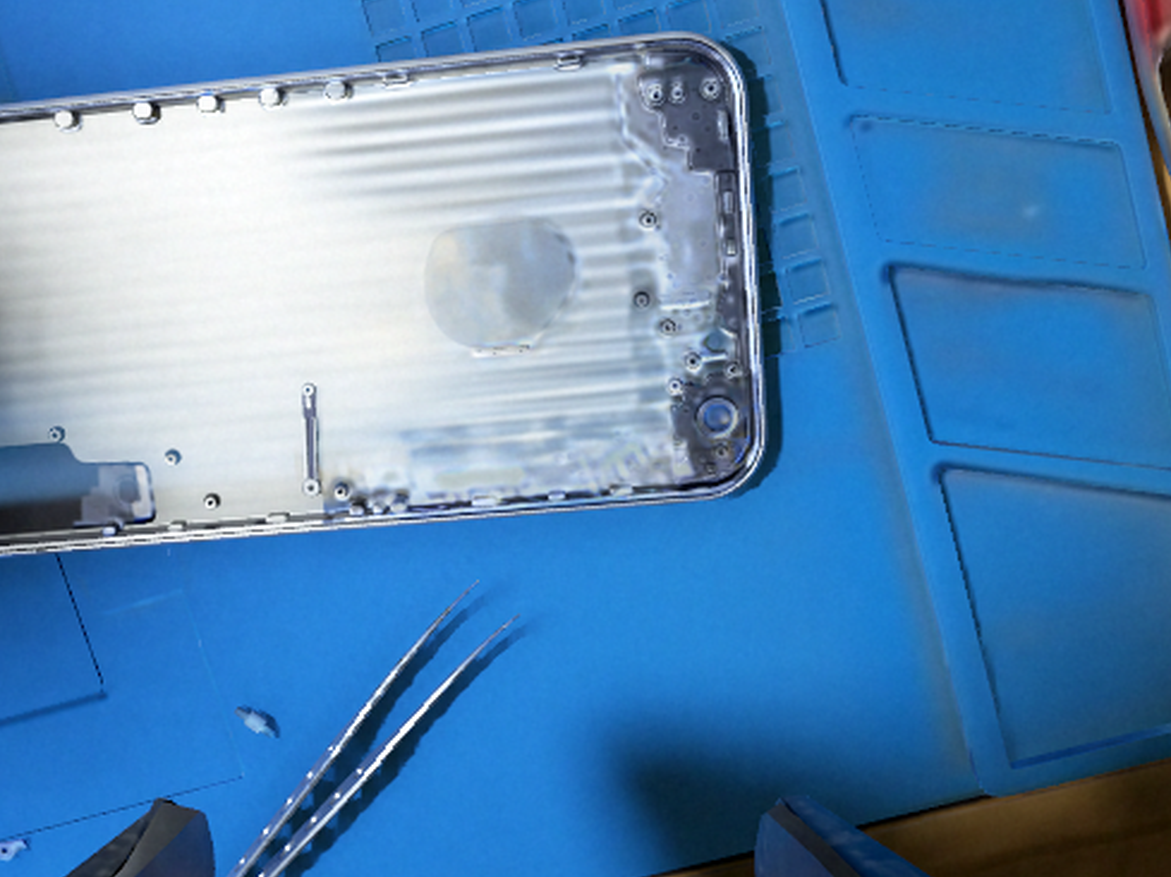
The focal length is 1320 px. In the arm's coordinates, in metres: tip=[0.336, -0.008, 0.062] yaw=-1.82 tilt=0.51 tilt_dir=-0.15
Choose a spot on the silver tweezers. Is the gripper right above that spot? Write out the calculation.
Silver tweezers: at (295, 847)
Spot straight below the gripper: (493, 540)
Offset right in the image ≈ -0.036 m
Offset up in the image ≈ -0.054 m
Image right, in the arm's axes = (cos(yaw), sin(yaw)) = (cos(-1.82), sin(-1.82)) = (-0.247, -0.969)
Image up, in the arm's axes = (-sin(yaw), cos(yaw)) = (0.969, -0.247)
Move = offset right · image right + offset up · image up = -0.036 · (-0.247, -0.969) + (-0.054) · (0.969, -0.247) = (-0.043, 0.048) m
New position = tip + move = (0.336, -0.008) + (-0.043, 0.048) = (0.293, 0.040) m
Distance to move = √((-0.043)² + 0.048²) = 0.064 m
Lined up (within 0.02 m)? 0.064 ≥ 0.02, so no
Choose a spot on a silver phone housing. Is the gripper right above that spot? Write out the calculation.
Silver phone housing: at (192, 233)
Spot straight below the gripper: (493, 540)
Offset right in the image ≈ -0.051 m
Offset up in the image ≈ 0.054 m
Image right, in the arm's axes = (cos(yaw), sin(yaw)) = (cos(-1.82), sin(-1.82)) = (-0.247, -0.969)
Image up, in the arm's axes = (-sin(yaw), cos(yaw)) = (0.969, -0.247)
Move = offset right · image right + offset up · image up = -0.051 · (-0.247, -0.969) + 0.054 · (0.969, -0.247) = (0.065, 0.036) m
New position = tip + move = (0.336, -0.008) + (0.065, 0.036) = (0.401, 0.028) m
Distance to move = √(0.065² + 0.036²) = 0.074 m
Lined up (within 0.02 m)? 0.074 ≥ 0.02, so no
